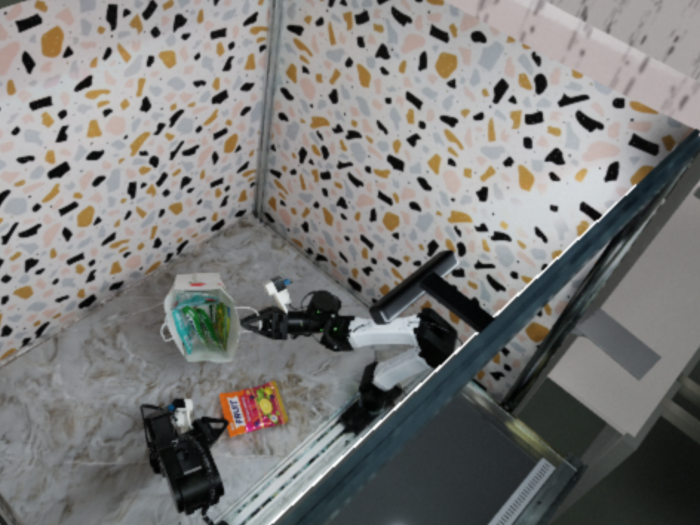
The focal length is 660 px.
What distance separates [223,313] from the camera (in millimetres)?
1764

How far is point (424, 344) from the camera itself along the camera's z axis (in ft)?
4.992

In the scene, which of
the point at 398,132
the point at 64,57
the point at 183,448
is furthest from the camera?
the point at 398,132

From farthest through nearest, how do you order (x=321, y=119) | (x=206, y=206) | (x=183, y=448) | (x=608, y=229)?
1. (x=206, y=206)
2. (x=321, y=119)
3. (x=183, y=448)
4. (x=608, y=229)

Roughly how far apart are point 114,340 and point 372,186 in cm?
85.6

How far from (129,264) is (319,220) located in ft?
1.994

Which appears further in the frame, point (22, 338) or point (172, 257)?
point (172, 257)

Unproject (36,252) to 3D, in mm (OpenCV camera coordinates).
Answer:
(-793, -25, 1634)

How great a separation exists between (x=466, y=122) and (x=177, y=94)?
0.733 metres

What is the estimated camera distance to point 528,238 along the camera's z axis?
164.2 centimetres

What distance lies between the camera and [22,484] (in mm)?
1534

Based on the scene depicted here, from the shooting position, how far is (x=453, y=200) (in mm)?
1750

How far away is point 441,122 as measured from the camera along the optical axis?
1665 mm

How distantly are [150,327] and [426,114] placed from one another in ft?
3.181

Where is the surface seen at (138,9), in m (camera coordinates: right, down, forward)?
(-0.466, -0.557, 1.458)

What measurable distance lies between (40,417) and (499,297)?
4.056ft

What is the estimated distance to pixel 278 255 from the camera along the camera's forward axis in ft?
7.086

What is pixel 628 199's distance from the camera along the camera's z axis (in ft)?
3.622

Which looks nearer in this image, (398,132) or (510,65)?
(510,65)

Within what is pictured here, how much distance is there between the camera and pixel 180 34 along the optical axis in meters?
1.592

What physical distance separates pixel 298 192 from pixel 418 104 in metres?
0.588

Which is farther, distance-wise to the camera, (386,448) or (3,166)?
(3,166)

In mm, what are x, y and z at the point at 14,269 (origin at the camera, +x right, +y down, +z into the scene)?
(-837, 16, 1606)
